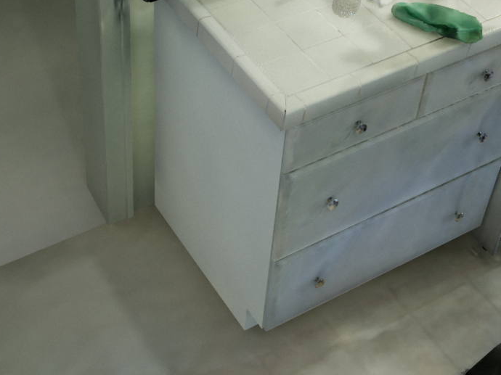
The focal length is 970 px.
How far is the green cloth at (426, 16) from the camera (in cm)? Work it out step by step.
True size: about 21.3 cm
Opposite edges: (392, 6), (481, 32)
Size in the image = sqrt((481 - 392)^2 + (32 - 6)^2) = 93 px
Depth = focal length * true size / size in the image = 970 * 21.3 / 93 = 222.2 cm
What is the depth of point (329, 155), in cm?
219.2
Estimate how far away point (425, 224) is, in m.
2.639
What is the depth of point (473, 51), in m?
2.222
